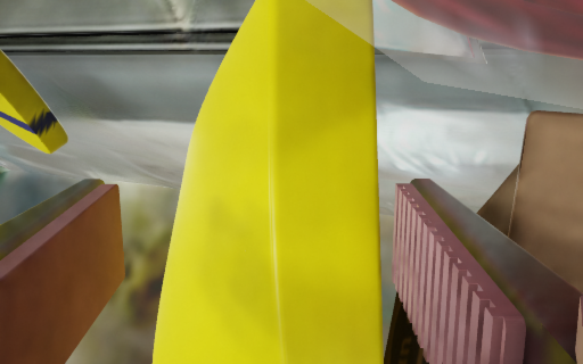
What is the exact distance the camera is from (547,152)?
11.1cm

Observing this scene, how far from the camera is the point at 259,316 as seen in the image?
0.111 metres

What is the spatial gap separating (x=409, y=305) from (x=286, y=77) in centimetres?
4.9

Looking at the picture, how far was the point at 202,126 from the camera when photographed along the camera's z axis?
6.16 inches

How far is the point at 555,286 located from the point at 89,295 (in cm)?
6.9

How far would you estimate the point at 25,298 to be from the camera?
0.237ft

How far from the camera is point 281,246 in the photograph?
0.356 ft

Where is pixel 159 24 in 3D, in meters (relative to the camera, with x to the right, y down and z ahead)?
(-0.076, -0.091, 0.340)

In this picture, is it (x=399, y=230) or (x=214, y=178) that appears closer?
(x=399, y=230)

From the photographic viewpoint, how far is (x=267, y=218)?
0.363ft

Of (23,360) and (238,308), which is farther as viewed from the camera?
(238,308)

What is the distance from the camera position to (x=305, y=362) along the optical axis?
10.6 centimetres

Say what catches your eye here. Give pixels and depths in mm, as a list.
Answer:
- yellow pouch (30, 117): 216 mm

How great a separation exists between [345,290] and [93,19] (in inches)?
12.24

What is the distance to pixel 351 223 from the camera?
0.113 m

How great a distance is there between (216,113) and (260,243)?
0.043 m

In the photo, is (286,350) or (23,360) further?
(286,350)

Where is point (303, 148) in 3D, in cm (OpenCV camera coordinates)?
(0.2, -0.6, 11.3)
